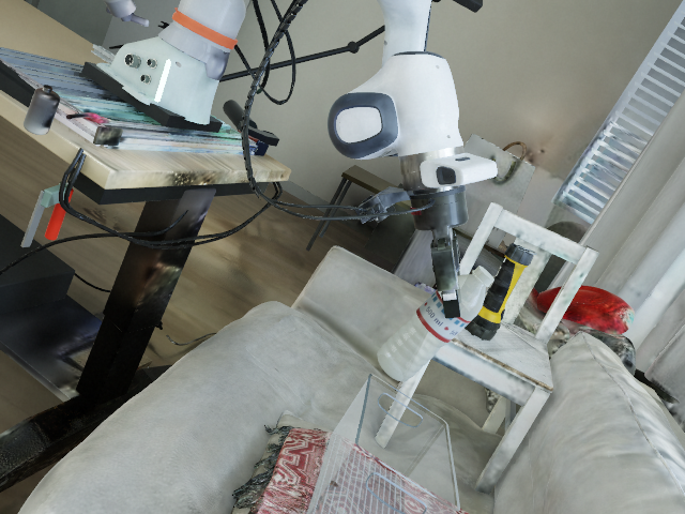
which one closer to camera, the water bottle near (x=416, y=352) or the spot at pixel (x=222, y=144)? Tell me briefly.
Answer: It looks like the water bottle near (x=416, y=352) is nearer.
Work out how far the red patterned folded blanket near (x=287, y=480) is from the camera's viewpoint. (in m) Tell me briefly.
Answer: The depth is 0.814 meters.
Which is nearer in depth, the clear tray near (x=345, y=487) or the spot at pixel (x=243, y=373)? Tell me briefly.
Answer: Looks like the clear tray near (x=345, y=487).
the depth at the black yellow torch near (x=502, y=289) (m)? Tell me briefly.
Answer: Around 1.188 meters.
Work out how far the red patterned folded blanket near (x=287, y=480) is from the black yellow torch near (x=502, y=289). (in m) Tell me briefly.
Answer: Close to 0.599 meters.
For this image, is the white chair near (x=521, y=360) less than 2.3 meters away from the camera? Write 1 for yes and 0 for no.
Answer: 1
